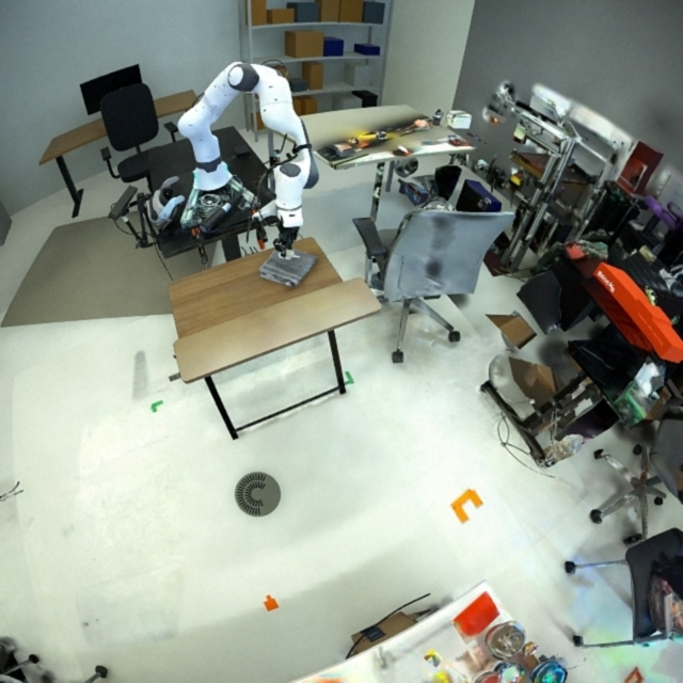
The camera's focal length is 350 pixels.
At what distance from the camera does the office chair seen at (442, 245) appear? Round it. Roughly 4ft
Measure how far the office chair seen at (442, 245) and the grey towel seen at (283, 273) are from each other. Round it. Roughly 2ft
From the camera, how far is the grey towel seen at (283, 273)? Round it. Roughly 4ft
